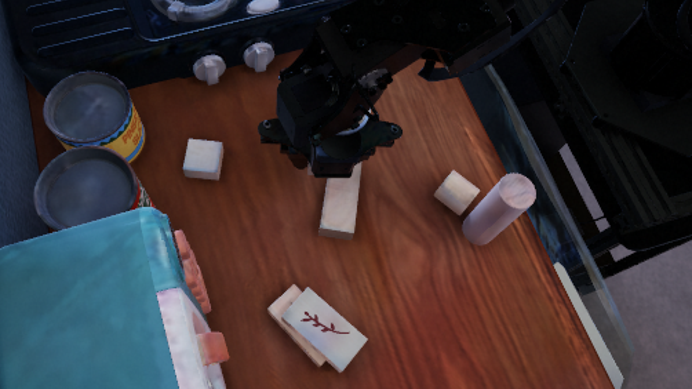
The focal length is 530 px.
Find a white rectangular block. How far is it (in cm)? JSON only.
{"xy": [305, 319], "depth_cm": 40.7}
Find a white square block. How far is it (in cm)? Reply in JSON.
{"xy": [203, 163], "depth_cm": 46.4}
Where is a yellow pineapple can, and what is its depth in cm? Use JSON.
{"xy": [77, 116], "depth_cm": 43.2}
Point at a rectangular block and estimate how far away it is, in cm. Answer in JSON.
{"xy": [281, 304], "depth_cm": 42.4}
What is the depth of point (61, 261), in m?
0.285
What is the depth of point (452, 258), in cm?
47.3
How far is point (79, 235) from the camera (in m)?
0.297
